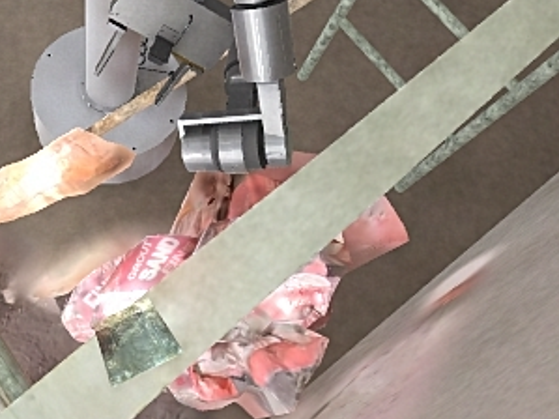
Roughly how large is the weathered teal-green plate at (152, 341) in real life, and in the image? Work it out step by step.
Real span ≈ 9.3 cm
Edge pixels: (102, 355), (166, 324)
Span in pixels = √((166 - 102)² + (355 - 324)²) = 71 px
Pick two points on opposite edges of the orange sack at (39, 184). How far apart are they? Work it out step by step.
Real span ≈ 11.4 cm
Edge pixels: (25, 159), (49, 203)
Span in pixels = √((49 - 25)² + (203 - 159)²) = 50 px
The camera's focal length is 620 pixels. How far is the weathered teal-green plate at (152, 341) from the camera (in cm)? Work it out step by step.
Distance from the camera = focal length · real span / span in pixels = 620 · 9.3 / 71 = 81.2 cm
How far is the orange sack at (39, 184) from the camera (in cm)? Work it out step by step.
Distance from the camera = focal length · real span / span in pixels = 620 · 11.4 / 50 = 141.4 cm
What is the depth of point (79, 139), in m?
1.419
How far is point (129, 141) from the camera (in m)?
1.985
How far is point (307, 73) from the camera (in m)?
2.472
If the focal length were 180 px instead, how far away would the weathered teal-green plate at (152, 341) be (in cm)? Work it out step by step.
Distance from the camera = focal length · real span / span in pixels = 180 · 9.3 / 71 = 23.6 cm
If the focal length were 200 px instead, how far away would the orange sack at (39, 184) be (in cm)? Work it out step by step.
Distance from the camera = focal length · real span / span in pixels = 200 · 11.4 / 50 = 45.6 cm
